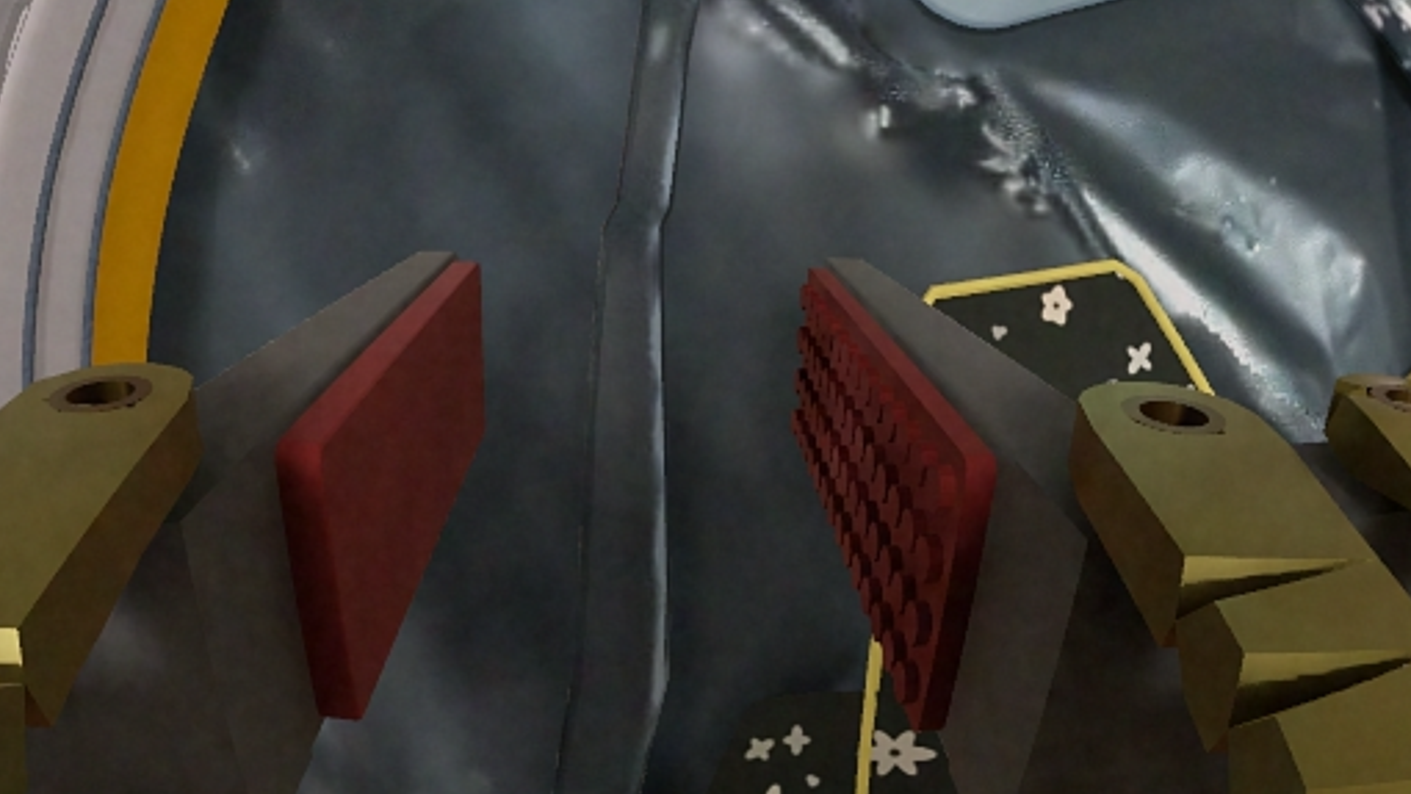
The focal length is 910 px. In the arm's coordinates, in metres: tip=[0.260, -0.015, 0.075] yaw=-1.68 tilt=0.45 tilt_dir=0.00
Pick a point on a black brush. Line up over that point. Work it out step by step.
Black brush: at (618, 751)
Where the gripper would land: (652, 390)
Gap right in the image ~ -0.005 m
Gap up in the image ~ -0.059 m
Image right, in the arm's axes = (cos(yaw), sin(yaw)) = (cos(-1.68), sin(-1.68)) = (-0.109, -0.994)
Image up, in the arm's axes = (-sin(yaw), cos(yaw)) = (0.994, -0.109)
Move = gap right * image right + gap up * image up = -0.005 * (-0.109, -0.994) + (-0.059) * (0.994, -0.109) = (-0.058, 0.011) m
New position = tip + move = (0.260, -0.015) + (-0.058, 0.011) = (0.202, -0.004) m
Distance to move = sqrt((-0.058)**2 + 0.011**2) = 0.059 m
Lined up before moving (within 0.02 m)? 0.059 >= 0.02, so no
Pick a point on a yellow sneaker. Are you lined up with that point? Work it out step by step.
Yellow sneaker: at (48, 269)
Where the gripper would land: (652, 390)
Gap right in the image ~ -0.089 m
Gap up in the image ~ 0.010 m
Image right, in the arm's axes = (cos(yaw), sin(yaw)) = (cos(-1.68), sin(-1.68)) = (-0.109, -0.994)
Image up, in the arm's axes = (-sin(yaw), cos(yaw)) = (0.994, -0.109)
Move = gap right * image right + gap up * image up = -0.089 * (-0.109, -0.994) + 0.010 * (0.994, -0.109) = (0.020, 0.087) m
New position = tip + move = (0.260, -0.015) + (0.020, 0.087) = (0.280, 0.072) m
Distance to move = sqrt(0.020**2 + 0.087**2) = 0.089 m
Lined up (within 0.02 m)? 0.089 >= 0.02, so no
